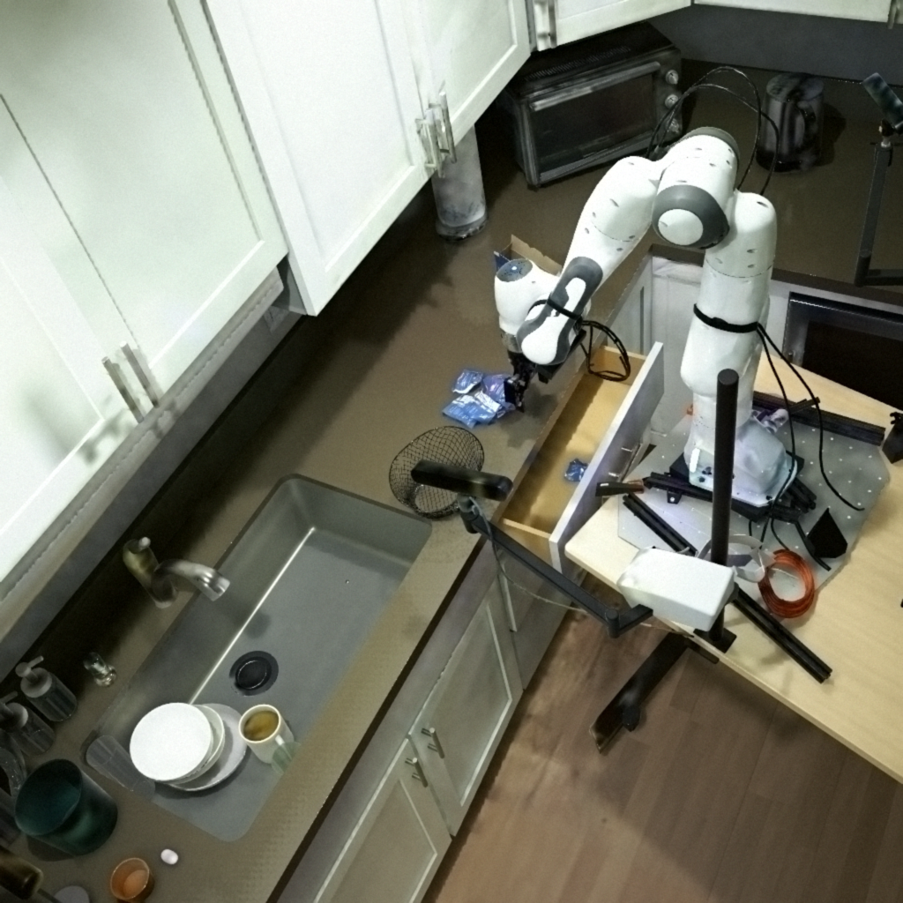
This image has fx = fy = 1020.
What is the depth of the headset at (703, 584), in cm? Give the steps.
Real span ≈ 23.9 cm
Edge pixels: (623, 595), (763, 577)
Span in the image = √((763 − 623)² + (595 − 577)²) = 141 px
Distance = focal length × real span / span in the image = 1020 × 23.9 / 141 = 172.9 cm
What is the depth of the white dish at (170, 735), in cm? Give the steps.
Real span ≈ 16.1 cm
Edge pixels: (130, 741), (213, 741)
Span in the image = 213 − 130 = 83 px
Distance = focal length × real span / span in the image = 1020 × 16.1 / 83 = 197.9 cm
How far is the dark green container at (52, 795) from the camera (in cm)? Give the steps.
Real span ≈ 17.7 cm
Edge pixels: (26, 777), (101, 846)
Span in the image = √((101 − 26)² + (846 − 777)²) = 102 px
Distance = focal length × real span / span in the image = 1020 × 17.7 / 102 = 177.0 cm
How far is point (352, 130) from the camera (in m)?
1.821
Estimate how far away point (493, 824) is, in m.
2.589
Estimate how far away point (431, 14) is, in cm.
194.0
